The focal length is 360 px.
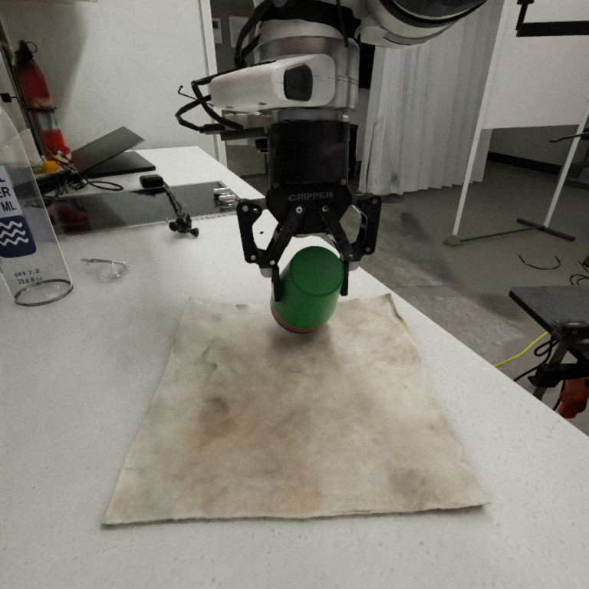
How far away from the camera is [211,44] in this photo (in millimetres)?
1572

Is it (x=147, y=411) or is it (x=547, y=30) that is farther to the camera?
(x=547, y=30)

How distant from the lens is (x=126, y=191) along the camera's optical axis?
0.982 metres

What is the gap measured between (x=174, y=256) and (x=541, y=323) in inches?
27.10

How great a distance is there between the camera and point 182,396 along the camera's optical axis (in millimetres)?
357

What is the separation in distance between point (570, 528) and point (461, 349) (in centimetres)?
19.7

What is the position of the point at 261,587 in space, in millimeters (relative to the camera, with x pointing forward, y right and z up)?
(227, -21, -185)

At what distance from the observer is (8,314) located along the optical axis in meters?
0.485

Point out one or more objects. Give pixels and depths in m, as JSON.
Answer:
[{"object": "green cup", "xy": [317, 284], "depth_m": 0.340}, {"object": "beige stained cloth", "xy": [209, 456], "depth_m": 0.301}, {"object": "fire extinguisher", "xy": [41, 97], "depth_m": 1.171}, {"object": "laptop", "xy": [114, 159], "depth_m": 1.294}]

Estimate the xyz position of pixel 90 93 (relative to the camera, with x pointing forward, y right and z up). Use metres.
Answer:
(1.477, -0.838, 0.828)

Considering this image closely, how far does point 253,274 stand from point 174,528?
38.5 centimetres

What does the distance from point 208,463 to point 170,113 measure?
1.716 m

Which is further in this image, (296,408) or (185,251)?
(185,251)

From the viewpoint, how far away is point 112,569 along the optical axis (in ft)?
0.771

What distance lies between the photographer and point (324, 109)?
0.964ft

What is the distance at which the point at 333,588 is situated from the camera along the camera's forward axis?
0.227 m

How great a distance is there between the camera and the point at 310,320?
38.7 cm
